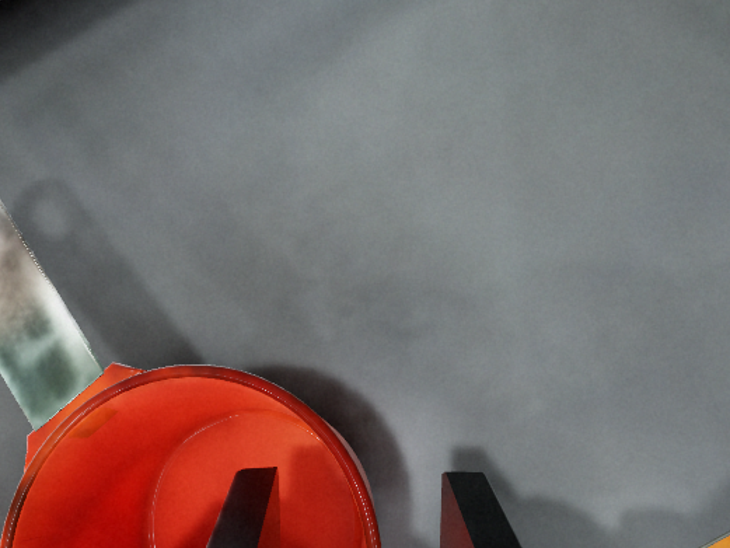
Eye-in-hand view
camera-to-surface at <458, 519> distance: 7.8 cm
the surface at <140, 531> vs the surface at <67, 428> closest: the surface at <67, 428>
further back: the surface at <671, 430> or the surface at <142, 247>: the surface at <142, 247>
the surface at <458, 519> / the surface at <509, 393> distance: 4.4 cm
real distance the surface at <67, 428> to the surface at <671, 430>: 10.9 cm
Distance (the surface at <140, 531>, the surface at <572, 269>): 10.3 cm
